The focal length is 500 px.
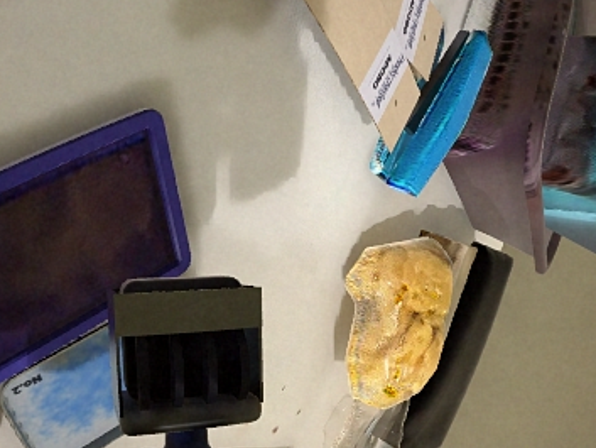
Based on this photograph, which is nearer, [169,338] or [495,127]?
[169,338]

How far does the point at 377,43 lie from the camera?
0.796ft

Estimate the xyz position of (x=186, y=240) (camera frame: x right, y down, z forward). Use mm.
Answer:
(-48, 7, 210)

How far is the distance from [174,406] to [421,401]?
341mm

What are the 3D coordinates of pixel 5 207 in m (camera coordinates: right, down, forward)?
(-0.097, -0.006, 0.144)

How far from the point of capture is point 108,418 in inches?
8.45

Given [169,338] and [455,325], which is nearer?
[169,338]

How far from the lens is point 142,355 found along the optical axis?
117mm

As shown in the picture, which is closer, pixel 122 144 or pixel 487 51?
pixel 122 144

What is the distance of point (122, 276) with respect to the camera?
0.192 m

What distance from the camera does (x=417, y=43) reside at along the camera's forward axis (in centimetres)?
28.2

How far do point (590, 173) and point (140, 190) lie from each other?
0.285m

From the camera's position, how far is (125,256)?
0.190 m

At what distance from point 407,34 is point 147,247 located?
0.619ft

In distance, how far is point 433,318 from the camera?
1.124 ft

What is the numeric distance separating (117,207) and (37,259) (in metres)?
0.037

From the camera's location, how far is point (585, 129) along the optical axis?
0.306 m
